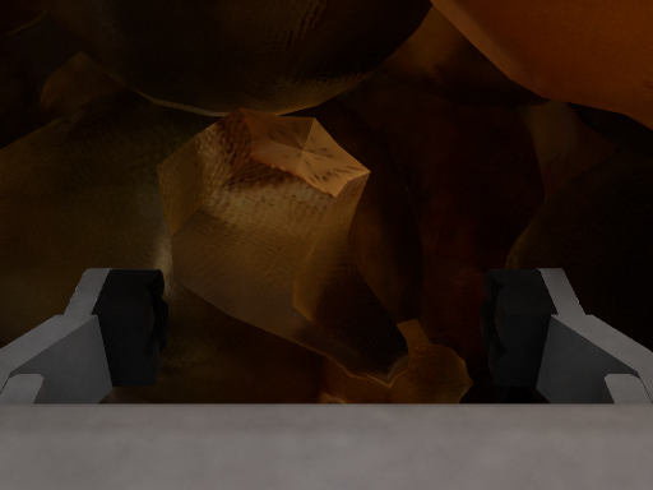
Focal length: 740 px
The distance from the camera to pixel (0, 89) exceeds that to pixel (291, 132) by 19.2 centimetres.
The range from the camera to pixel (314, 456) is 9.4 centimetres.
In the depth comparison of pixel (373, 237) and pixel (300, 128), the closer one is pixel (300, 128).
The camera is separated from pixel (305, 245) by 10.1 centimetres.
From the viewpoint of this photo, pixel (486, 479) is 9.1 centimetres away.
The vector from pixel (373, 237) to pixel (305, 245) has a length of 9.5 centimetres.
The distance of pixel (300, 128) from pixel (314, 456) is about 4.2 centimetres.
